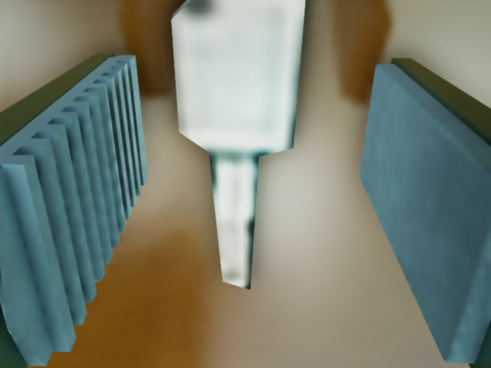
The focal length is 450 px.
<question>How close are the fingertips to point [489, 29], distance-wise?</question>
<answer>47mm.</answer>
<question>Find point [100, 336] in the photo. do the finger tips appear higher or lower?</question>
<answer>Higher.</answer>
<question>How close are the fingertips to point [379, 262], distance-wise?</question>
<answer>69mm.</answer>
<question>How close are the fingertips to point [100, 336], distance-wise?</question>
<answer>117mm.</answer>
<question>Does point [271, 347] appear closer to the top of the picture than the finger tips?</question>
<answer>No.</answer>
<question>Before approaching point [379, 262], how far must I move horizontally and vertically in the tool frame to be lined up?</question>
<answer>Right by 38mm / down by 53mm.</answer>
